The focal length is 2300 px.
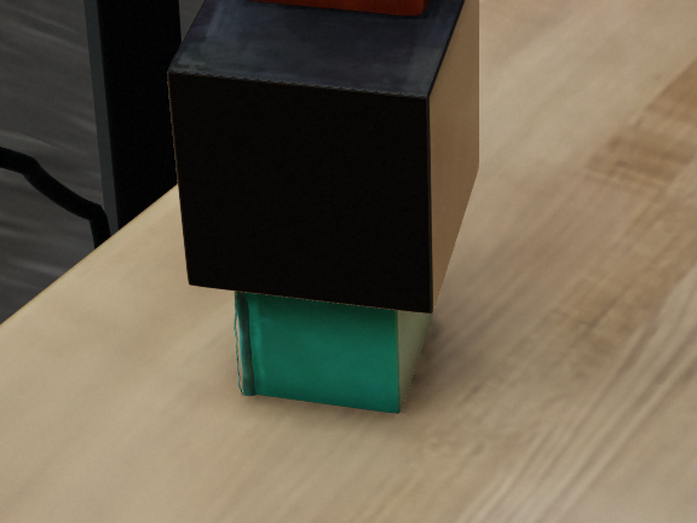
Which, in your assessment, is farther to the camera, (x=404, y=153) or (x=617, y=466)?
(x=617, y=466)

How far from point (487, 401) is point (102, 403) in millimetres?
107

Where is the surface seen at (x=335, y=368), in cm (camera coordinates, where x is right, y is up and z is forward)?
(-0.3, -2.9, 62.5)

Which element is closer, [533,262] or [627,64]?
[533,262]

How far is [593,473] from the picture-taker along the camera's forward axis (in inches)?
23.98

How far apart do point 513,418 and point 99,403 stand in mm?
115

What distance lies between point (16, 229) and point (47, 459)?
5.767 ft

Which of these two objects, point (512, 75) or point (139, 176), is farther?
point (139, 176)

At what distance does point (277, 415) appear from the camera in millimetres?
632

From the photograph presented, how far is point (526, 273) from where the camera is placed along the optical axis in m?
0.678

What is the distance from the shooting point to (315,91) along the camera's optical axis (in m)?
0.558

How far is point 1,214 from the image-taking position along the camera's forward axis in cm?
237.8

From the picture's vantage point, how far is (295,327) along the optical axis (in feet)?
2.032

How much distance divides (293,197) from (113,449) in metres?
0.095

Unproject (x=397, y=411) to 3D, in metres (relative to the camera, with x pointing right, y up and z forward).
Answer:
(0.013, -0.041, 0.629)

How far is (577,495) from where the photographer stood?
23.73 inches

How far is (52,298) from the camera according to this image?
26.62 inches
